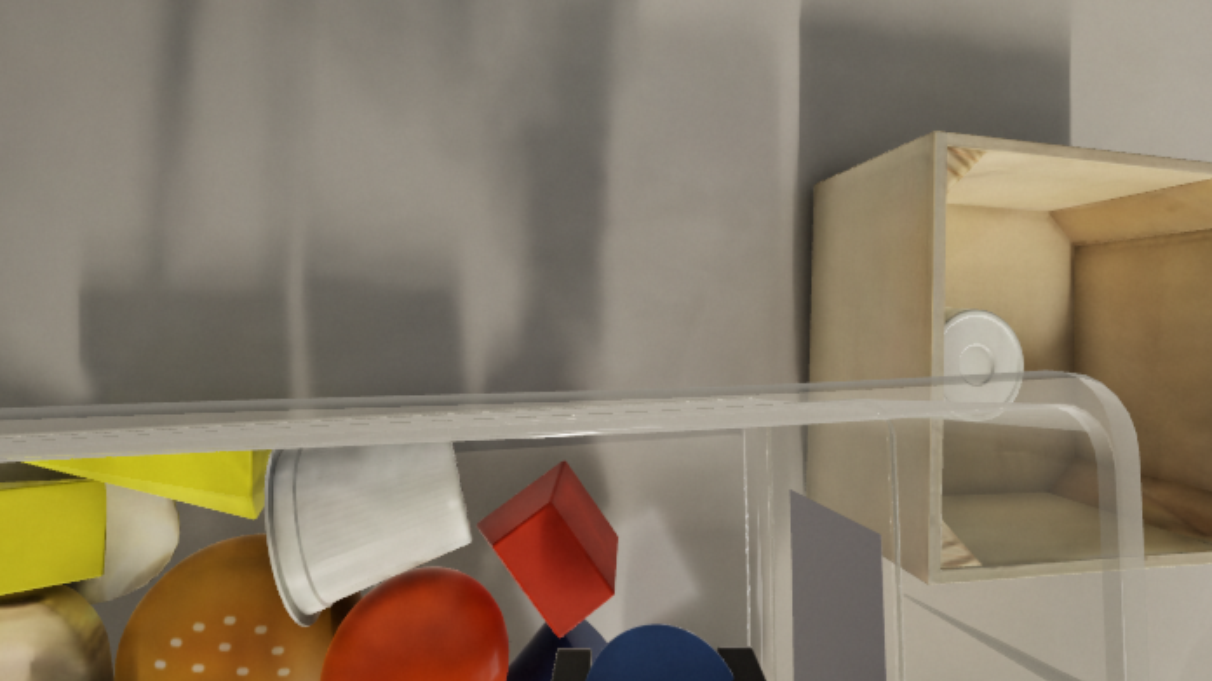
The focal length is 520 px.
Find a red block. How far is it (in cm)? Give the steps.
Location: (561, 512)
Endpoints: (519, 491), (601, 605)
Span in the image = √((601 − 519)² + (605 − 491)²) = 140 px
Real span ≈ 4.4 cm
Distance = focal length × real span / span in the image = 520 × 4.4 / 140 = 16.3 cm
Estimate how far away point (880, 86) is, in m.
0.222
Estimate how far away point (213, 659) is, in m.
0.148
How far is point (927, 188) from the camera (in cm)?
15.5
